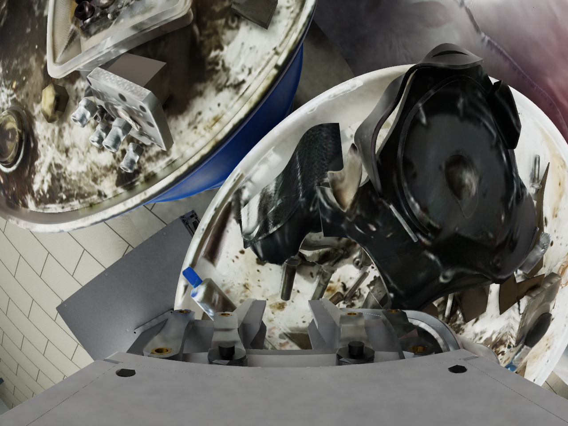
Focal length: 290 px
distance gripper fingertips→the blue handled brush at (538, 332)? 37.2 cm
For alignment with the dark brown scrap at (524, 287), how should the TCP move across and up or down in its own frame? right 30.1 cm, then down 1.9 cm
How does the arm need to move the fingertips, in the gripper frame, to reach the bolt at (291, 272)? right 0.4 cm, then up 2.1 cm, then forward 7.5 cm
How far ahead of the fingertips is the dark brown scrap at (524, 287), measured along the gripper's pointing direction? 9.4 cm
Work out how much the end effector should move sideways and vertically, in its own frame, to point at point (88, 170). left 20.2 cm, then up 11.6 cm
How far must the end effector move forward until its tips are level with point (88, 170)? 5.9 cm
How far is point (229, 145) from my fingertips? 19.4 cm
